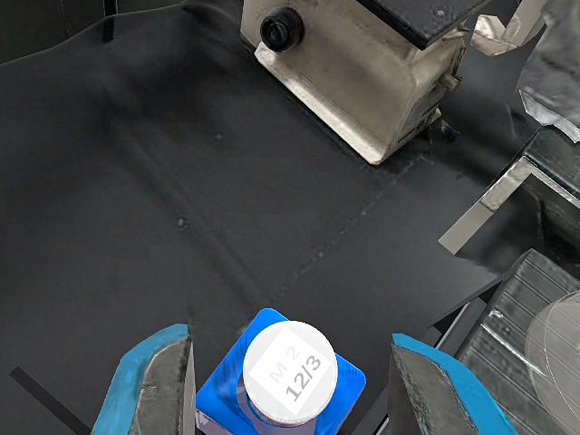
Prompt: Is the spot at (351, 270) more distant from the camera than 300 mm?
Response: yep

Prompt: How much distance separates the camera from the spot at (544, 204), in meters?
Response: 0.52 m

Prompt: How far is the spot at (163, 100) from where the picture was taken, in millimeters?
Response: 502 mm

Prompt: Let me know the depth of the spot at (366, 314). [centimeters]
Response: 41 cm

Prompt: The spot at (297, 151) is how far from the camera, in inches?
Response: 20 in

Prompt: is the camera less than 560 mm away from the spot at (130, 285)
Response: yep

